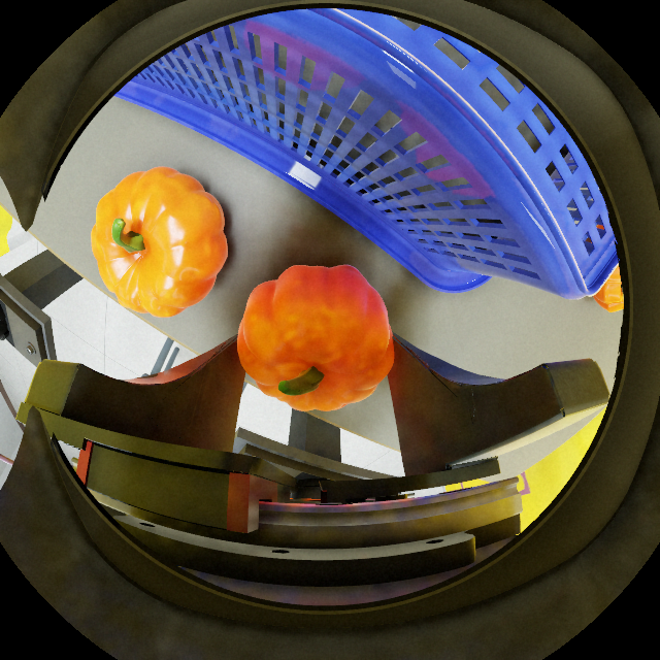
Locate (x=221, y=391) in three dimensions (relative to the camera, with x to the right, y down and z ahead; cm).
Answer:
(-4.8, 2.7, 11.0)

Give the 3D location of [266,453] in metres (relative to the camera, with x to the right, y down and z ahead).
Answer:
(-0.063, 0.122, 0.245)

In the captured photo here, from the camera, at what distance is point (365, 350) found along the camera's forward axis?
108mm

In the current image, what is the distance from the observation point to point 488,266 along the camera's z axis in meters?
0.089

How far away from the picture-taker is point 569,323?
0.176m

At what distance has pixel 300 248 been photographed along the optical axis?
0.482 feet

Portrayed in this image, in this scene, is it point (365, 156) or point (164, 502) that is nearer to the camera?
point (164, 502)

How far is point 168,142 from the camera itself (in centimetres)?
10.7

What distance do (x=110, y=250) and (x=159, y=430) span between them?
0.095 m

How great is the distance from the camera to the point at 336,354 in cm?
11.0

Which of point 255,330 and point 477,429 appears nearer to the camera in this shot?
point 477,429

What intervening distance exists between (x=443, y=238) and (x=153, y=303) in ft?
0.445

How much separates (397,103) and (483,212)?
0.117 ft

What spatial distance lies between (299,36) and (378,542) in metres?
0.085

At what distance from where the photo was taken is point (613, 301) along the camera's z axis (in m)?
0.123

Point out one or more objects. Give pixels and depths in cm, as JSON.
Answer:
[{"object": "orange pumpkin", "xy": [317, 326], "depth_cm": 10.4}, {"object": "blue plastic basket", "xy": [508, 186], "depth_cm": 4.2}]

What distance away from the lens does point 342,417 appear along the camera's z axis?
0.228m

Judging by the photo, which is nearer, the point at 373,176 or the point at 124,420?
the point at 124,420
